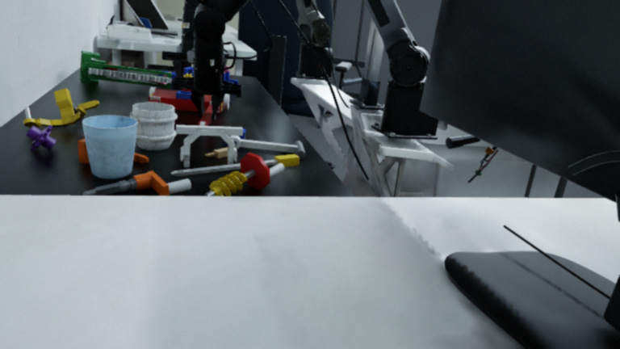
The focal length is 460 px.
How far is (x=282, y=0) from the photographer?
6.957ft

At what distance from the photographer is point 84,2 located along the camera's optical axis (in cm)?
156.0

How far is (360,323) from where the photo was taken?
35.4 cm

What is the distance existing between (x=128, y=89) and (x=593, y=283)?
1.205 meters

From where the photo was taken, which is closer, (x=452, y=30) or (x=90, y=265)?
(x=90, y=265)

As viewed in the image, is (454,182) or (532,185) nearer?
(454,182)

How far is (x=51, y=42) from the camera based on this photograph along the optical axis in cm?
118.8

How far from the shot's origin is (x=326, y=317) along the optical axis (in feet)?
1.166

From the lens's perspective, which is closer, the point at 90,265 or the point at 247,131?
the point at 90,265

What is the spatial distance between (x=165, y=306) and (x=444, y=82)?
0.420m

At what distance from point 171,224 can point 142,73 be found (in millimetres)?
1228

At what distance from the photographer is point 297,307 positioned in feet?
1.193

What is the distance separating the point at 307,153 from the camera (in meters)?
0.921

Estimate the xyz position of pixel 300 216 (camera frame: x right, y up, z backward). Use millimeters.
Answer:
(-11, -47, -521)

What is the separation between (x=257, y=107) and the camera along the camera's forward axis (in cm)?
126.4

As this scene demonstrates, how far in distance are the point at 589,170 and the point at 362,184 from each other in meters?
0.868

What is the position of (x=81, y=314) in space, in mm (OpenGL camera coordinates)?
(-163, -100, -327)
